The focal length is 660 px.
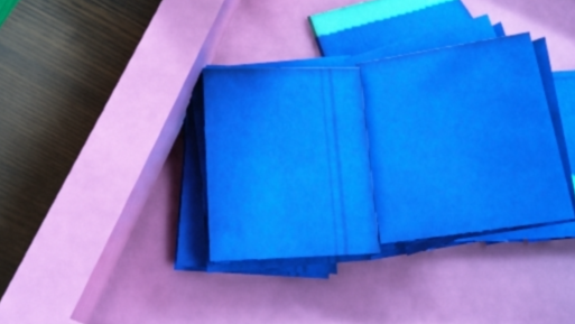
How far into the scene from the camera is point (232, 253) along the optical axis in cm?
27.1

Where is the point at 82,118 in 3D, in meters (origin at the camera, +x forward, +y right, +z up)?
(0.319, -0.100, 0.021)

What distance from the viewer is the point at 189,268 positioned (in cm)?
29.9

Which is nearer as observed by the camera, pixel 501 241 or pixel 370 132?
pixel 370 132

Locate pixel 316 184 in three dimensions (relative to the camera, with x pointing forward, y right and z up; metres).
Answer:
(0.283, 0.012, -0.010)

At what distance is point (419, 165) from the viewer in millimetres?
286

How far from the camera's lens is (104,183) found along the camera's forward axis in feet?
0.75

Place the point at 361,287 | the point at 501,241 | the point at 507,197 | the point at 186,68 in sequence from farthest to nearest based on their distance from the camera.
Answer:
the point at 501,241 → the point at 361,287 → the point at 507,197 → the point at 186,68

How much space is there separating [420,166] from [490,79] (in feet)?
0.16

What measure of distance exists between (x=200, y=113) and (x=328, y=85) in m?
0.06

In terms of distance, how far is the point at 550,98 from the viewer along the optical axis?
29.5 cm

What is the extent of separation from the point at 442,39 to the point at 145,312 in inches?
7.16

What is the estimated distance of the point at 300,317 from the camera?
306 mm

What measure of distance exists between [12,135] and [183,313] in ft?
0.38

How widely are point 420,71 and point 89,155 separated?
0.15 meters

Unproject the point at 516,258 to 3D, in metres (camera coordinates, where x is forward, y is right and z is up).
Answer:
(0.345, 0.118, -0.050)

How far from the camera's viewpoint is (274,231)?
10.83 inches

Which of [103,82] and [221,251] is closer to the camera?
[221,251]

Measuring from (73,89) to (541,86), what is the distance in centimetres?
21.8

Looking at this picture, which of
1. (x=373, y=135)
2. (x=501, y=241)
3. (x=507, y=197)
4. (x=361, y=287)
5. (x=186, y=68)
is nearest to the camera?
(x=186, y=68)

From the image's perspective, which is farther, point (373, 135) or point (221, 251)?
point (373, 135)

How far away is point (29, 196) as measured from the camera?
0.984 ft

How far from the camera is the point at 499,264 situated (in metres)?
0.34
